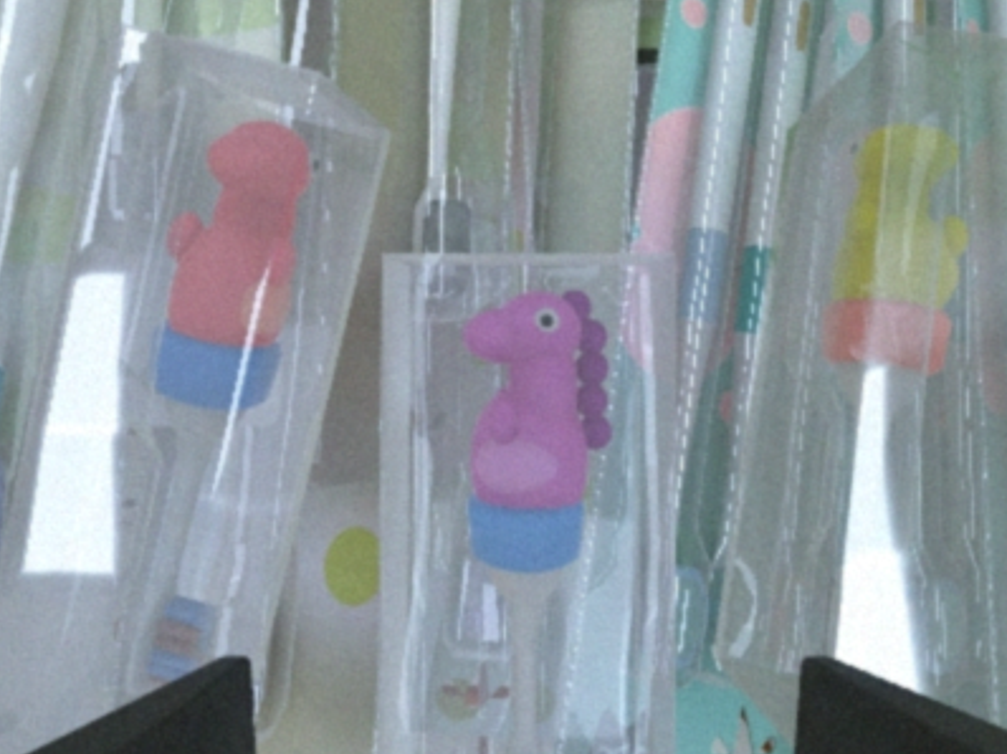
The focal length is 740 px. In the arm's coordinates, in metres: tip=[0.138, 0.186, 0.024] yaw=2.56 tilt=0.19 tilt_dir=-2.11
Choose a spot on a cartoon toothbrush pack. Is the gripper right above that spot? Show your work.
Cartoon toothbrush pack: pixel (568, 393)
Going straight down, the gripper lands at: (512, 567)
Gap right in the picture ≈ 0.009 m
Gap up in the picture ≈ 0.030 m
Picture right, in the arm's axes = (cos(yaw), sin(yaw)) = (cos(2.56), sin(2.56)) = (-0.836, 0.549)
Picture up, in the arm's axes = (-sin(yaw), cos(yaw)) = (-0.549, -0.836)
Move = gap right × picture right + gap up × picture up = 0.009 × (-0.836, 0.549) + 0.030 × (-0.549, -0.836) = (-0.024, -0.020) m
New position = tip + move = (0.138, 0.186) + (-0.024, -0.020) = (0.114, 0.166) m
Length of the move = √((-0.024)² + (-0.020)²) = 0.031 m
Lined up (within 0.02 m)? 0.031 ≥ 0.02, so no
